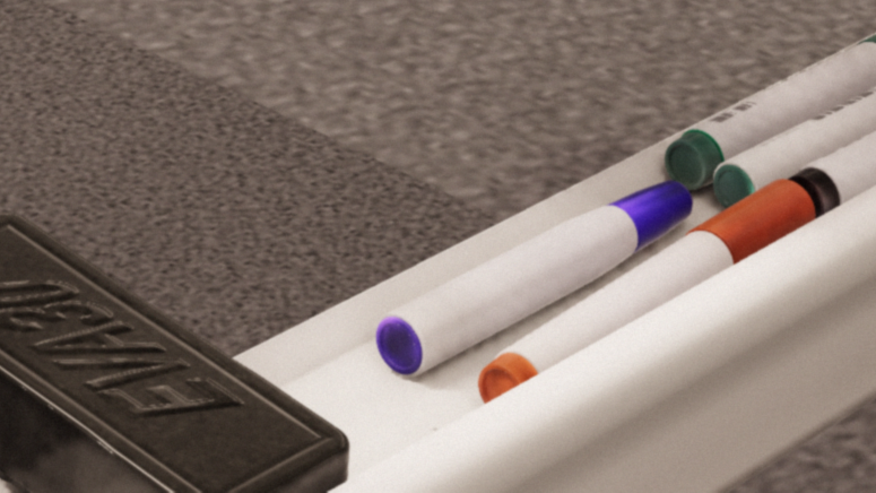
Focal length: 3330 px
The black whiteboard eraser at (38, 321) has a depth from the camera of 81 cm.
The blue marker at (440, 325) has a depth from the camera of 86 cm.
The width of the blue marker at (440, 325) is 2 cm.
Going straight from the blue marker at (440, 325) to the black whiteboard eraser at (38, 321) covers 11 cm.
